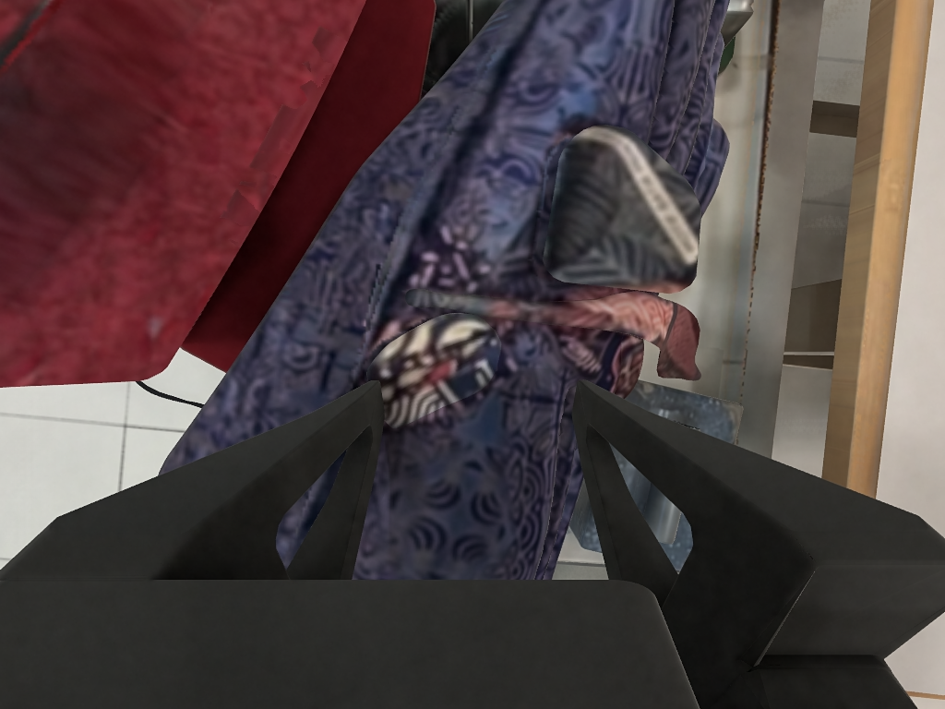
For the TCP to aim directly at the point at (501, 90), the required in-plane correction is 8 mm right and 85 mm up.
The Euclidean distance from the gripper fingertips to the point at (843, 356) is 269 mm.
Centering the claw on the point at (430, 364) means moving it 16 mm left and 7 mm up.
Counting only the direction the gripper points, the point at (430, 364) is ahead of the jaw tips by 8 mm.
